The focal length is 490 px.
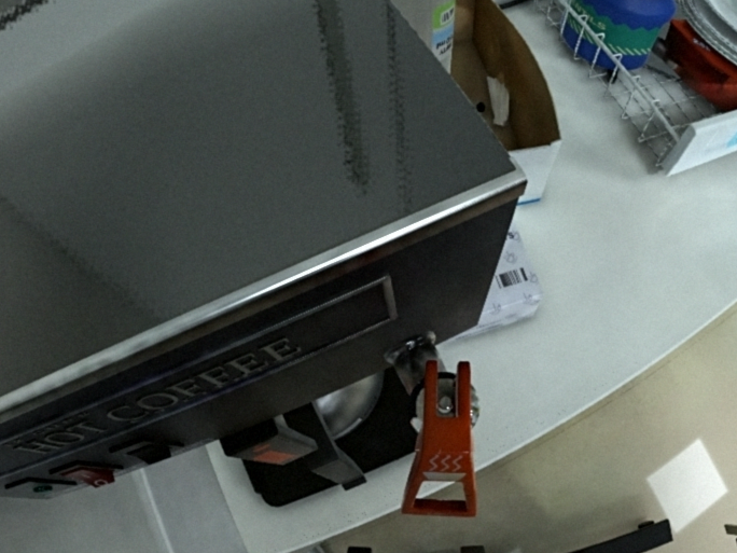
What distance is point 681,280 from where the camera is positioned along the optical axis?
1.709 feet

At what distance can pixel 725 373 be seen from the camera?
1.24m

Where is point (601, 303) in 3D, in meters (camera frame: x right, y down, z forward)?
(0.273, 0.036, 0.525)

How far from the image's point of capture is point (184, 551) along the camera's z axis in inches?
13.77

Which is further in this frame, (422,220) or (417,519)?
(417,519)

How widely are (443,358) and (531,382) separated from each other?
3.98 inches

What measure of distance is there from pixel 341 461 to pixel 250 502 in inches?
8.06

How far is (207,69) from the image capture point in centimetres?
11.7

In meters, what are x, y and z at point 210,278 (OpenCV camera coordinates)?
(-0.031, 0.001, 0.093)

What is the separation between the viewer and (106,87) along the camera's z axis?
0.12 m

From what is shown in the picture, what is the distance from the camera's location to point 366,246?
93mm

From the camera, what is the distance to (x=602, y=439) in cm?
123.2

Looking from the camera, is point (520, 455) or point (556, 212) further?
point (520, 455)

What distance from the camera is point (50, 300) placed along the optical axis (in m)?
0.10

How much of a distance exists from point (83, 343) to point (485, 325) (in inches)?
17.78

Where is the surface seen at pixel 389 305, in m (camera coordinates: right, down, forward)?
(0.005, 0.007, 0.122)

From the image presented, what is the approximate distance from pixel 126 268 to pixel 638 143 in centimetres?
69.5

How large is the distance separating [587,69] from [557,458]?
1035 millimetres

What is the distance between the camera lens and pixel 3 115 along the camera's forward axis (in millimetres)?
124

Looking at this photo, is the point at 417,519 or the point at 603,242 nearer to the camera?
the point at 603,242

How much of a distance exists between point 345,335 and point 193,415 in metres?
0.06

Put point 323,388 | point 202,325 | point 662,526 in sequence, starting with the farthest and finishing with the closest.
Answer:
point 662,526, point 323,388, point 202,325

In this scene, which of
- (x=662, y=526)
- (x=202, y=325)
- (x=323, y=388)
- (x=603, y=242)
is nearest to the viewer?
(x=202, y=325)
